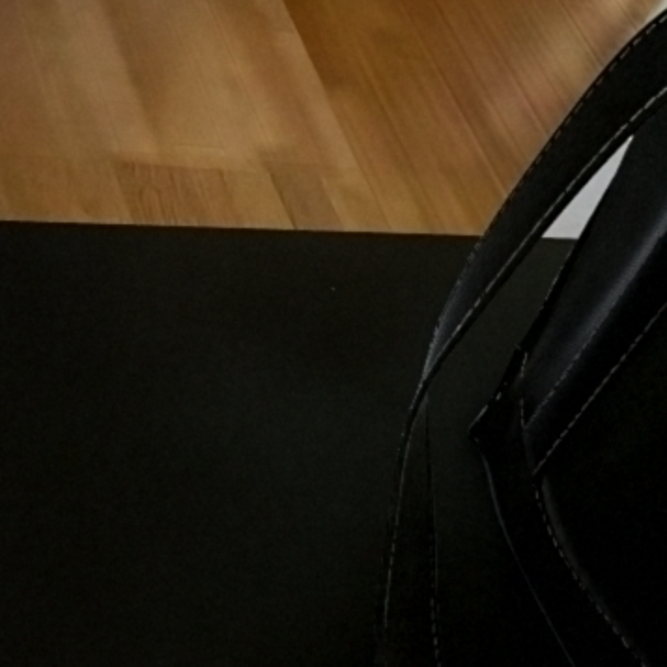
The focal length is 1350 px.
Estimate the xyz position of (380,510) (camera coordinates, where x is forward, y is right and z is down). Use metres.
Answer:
(0.592, 0.020, 0.078)

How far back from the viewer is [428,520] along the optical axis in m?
0.494

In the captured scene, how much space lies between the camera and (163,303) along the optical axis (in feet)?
2.103

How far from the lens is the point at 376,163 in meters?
1.564

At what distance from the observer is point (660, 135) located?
58.7cm

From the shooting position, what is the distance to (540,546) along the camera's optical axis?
578 millimetres

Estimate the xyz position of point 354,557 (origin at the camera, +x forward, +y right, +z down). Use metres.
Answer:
(0.569, 0.008, 0.095)

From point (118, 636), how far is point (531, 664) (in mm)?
173

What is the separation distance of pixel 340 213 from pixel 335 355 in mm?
835

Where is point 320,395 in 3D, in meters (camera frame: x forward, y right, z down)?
(0.631, -0.006, 0.029)

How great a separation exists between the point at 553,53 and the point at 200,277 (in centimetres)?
132.8

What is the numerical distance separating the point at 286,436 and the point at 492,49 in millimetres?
1320

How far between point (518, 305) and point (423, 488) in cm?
25.9

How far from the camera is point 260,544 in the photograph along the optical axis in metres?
0.559

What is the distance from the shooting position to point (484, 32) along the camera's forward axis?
6.100 feet

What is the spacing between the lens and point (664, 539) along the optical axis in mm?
505

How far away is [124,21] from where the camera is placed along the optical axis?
159.3 cm
